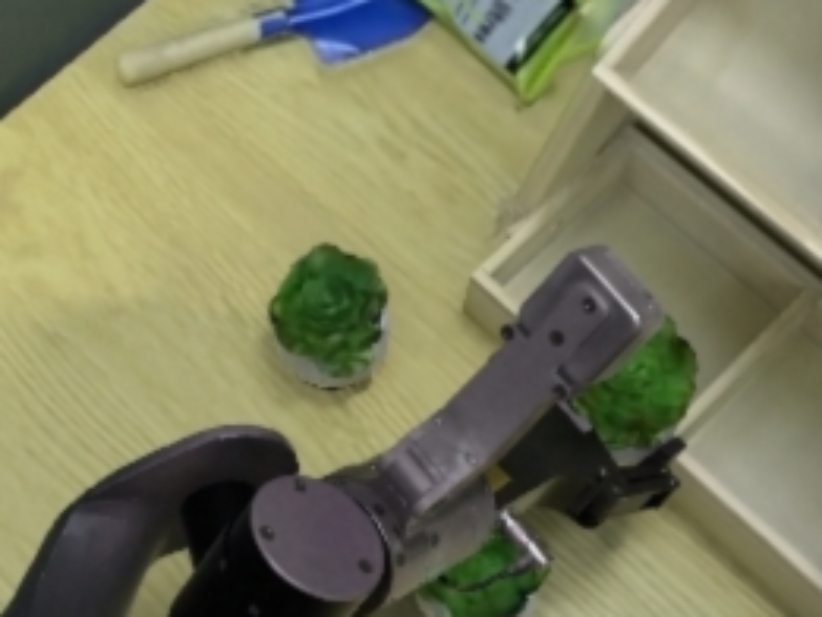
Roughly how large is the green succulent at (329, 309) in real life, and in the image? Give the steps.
Real size ≈ 8.2 cm
Edges: (329, 243), (329, 389)
Apparent size = 389 - 243 = 146 px
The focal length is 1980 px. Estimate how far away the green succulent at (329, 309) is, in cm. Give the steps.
Distance = focal length * real size / apparent size = 1980 * 8.2 / 146 = 111.2 cm
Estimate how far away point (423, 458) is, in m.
0.801
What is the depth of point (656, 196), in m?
1.119
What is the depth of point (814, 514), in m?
1.042
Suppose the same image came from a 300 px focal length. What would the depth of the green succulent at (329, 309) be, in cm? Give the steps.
Distance = focal length * real size / apparent size = 300 * 8.2 / 146 = 16.8 cm
